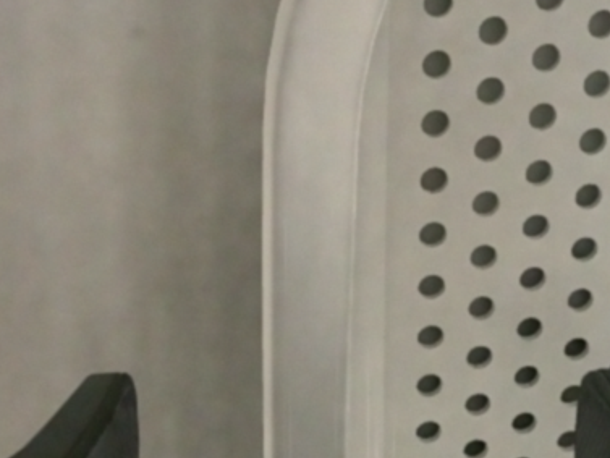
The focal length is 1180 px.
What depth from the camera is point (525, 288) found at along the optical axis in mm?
247

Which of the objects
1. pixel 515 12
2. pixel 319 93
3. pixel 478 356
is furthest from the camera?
pixel 478 356

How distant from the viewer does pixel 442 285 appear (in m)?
0.25

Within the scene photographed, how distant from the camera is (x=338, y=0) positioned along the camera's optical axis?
0.13 metres

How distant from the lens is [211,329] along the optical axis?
0.807ft

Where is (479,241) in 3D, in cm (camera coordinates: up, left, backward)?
(-0.3, -3.5, -24.0)

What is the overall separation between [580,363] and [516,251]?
3.2cm

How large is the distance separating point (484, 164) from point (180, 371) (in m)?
0.08

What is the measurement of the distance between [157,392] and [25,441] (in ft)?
0.10

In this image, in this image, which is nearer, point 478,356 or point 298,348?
point 298,348

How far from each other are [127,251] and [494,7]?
86mm

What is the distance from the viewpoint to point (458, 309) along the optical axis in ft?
0.81

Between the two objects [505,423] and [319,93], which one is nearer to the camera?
[319,93]

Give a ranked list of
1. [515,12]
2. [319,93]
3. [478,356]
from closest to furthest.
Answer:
[319,93], [515,12], [478,356]

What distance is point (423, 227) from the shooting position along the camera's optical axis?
0.796 feet

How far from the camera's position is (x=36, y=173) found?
0.23m

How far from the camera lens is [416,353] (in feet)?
0.82

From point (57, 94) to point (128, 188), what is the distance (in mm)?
23

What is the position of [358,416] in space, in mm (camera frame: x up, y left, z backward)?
(-40, -11, -252)

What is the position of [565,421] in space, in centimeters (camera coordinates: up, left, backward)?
(-4.2, -5.8, -26.2)

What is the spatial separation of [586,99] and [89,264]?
0.10 metres

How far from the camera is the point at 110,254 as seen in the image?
23.5cm
